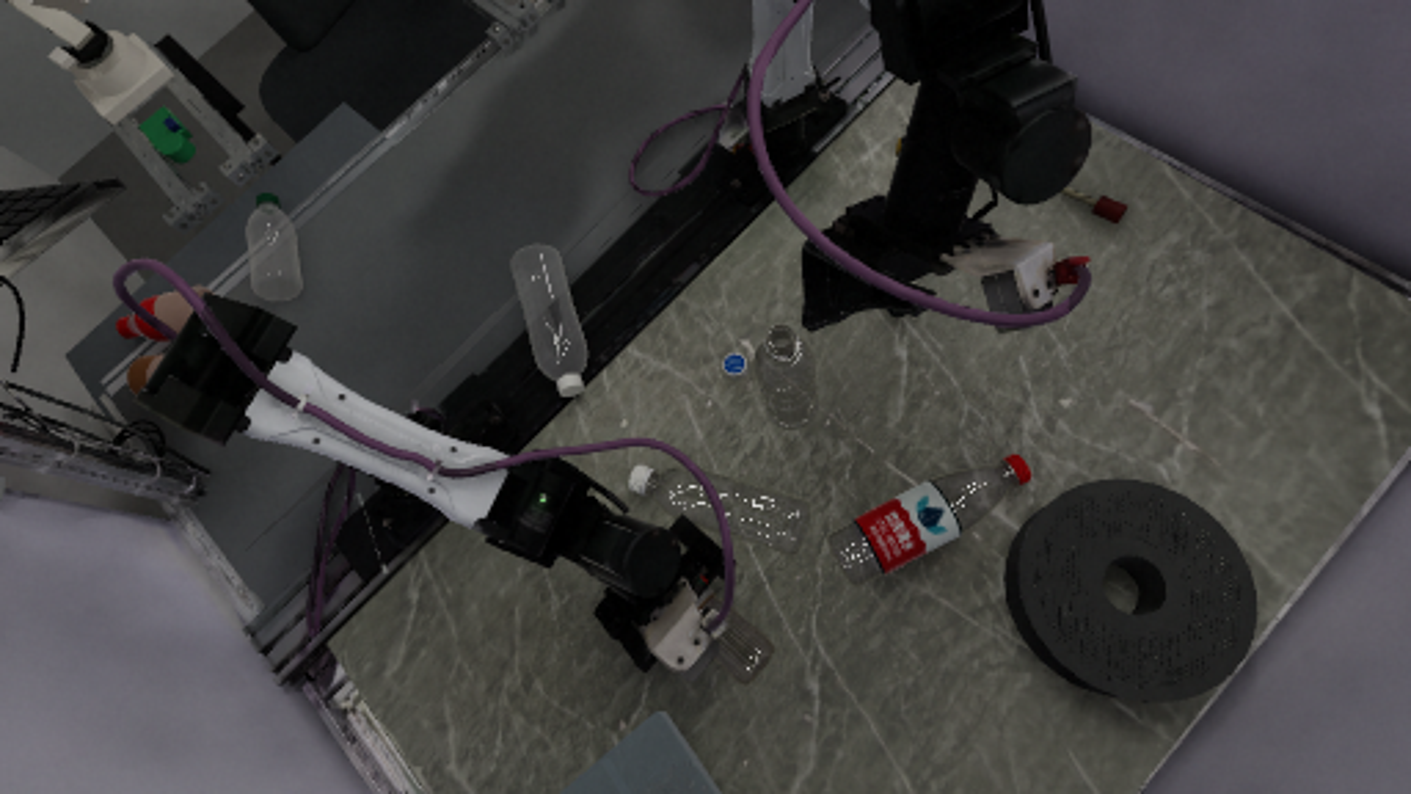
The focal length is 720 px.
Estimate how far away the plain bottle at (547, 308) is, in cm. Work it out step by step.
Real size: about 20.4 cm
Opposite edges: (529, 245), (573, 396)
Apparent size = sqrt((573 - 529)^2 + (396 - 245)^2) = 157 px
Depth = focal length * real size / apparent size = 720 * 20.4 / 157 = 93.6 cm
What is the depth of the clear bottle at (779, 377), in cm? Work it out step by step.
Real size: about 6.3 cm
Opposite edges: (755, 377), (818, 377)
Apparent size = 818 - 755 = 63 px
Depth = focal length * real size / apparent size = 720 * 6.3 / 63 = 72.0 cm
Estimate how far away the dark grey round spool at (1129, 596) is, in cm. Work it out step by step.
Real size: about 19.9 cm
Opposite edges: (1129, 479), (1129, 699)
Apparent size = 699 - 479 = 220 px
Depth = focal length * real size / apparent size = 720 * 19.9 / 220 = 65.1 cm
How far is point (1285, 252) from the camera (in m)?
0.806
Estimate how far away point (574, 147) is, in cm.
103.7
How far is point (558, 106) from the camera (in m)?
1.073
